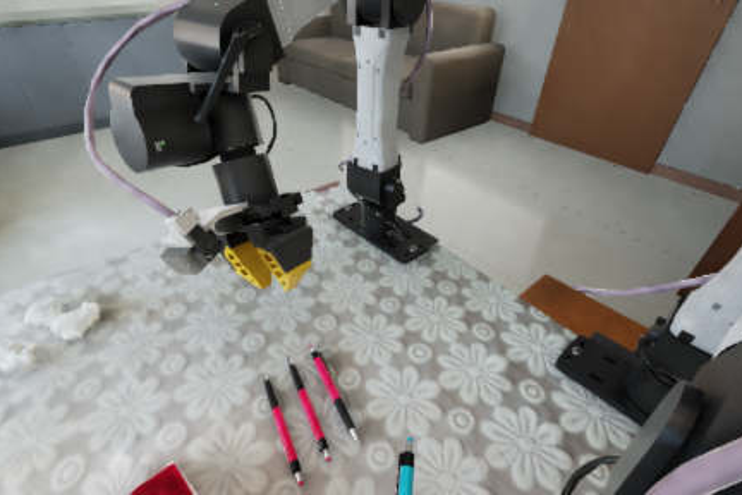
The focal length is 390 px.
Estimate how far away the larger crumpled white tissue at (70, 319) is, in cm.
56.3
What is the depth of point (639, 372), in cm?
42.4
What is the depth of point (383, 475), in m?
0.393
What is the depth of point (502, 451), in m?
0.411
